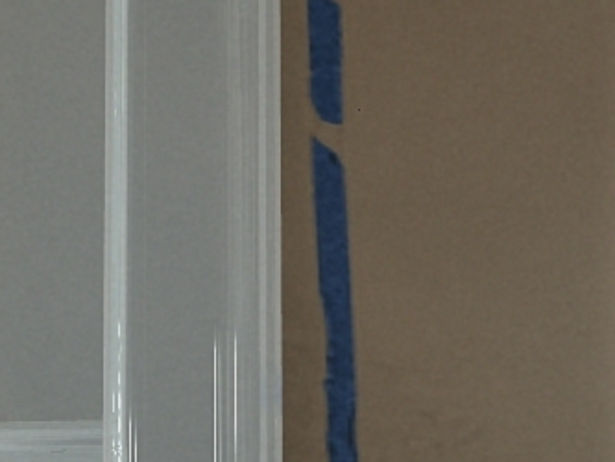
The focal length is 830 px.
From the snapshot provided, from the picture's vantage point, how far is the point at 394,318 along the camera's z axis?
26.5 centimetres

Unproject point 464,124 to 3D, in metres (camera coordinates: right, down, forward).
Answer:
(0.049, -0.033, 0.277)

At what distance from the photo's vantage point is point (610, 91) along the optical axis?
0.29 metres

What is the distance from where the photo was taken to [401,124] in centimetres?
27.4

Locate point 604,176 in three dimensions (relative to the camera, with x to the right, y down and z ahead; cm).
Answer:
(9.3, -1.6, 28.2)

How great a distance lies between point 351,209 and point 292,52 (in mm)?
54

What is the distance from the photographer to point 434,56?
279mm

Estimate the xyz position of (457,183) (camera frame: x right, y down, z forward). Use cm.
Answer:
(4.7, -1.4, 27.4)

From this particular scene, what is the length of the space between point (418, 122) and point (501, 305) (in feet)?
0.21

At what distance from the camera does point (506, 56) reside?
282mm

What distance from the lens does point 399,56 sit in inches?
10.91

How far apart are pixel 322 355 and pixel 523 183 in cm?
8.5

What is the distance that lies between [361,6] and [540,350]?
12.3 cm

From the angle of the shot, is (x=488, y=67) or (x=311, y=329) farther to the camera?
(x=488, y=67)

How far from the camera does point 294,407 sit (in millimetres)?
256

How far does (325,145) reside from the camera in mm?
270

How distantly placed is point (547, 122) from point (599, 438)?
101 mm

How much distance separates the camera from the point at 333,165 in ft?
0.88

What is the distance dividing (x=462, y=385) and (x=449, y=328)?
0.02 m
